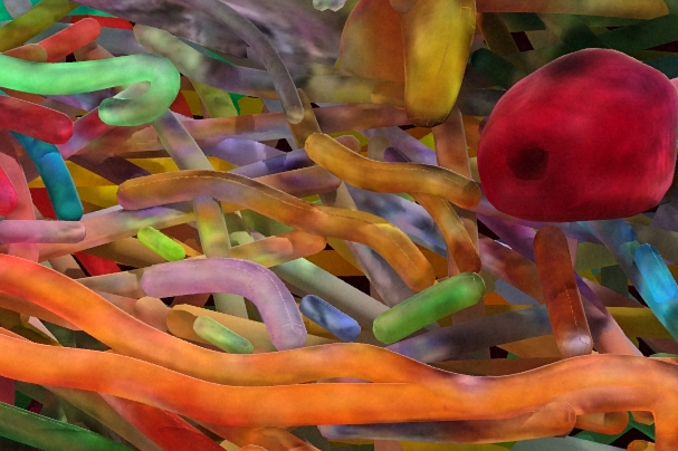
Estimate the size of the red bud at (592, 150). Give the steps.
Actual size ≈ 3.2 cm
Edges: (577, 220), (616, 50)
Apparent size = √((616 − 577)² + (220 − 50)²) = 174 px
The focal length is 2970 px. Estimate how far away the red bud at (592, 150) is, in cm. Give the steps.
Depth = focal length × actual size / apparent size = 2970 × 3.2 / 174 = 54.6 cm
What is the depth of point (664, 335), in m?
0.57
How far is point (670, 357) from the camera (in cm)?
53.5
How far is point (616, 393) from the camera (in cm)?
48.7
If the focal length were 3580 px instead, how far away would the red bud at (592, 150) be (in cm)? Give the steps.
Depth = focal length × actual size / apparent size = 3580 × 3.2 / 174 = 65.8 cm
